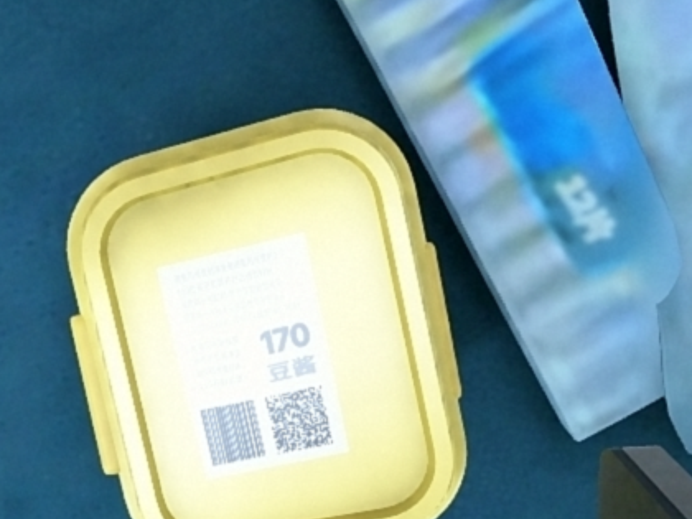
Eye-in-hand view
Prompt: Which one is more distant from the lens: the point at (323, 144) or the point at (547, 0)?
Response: the point at (547, 0)

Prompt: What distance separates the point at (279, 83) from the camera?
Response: 10.6 inches

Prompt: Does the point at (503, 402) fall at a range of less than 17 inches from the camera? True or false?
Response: true

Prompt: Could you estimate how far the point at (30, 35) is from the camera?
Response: 10.4 inches

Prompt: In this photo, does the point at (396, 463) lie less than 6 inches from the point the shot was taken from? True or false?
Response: false

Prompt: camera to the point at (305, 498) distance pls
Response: 9.1 inches

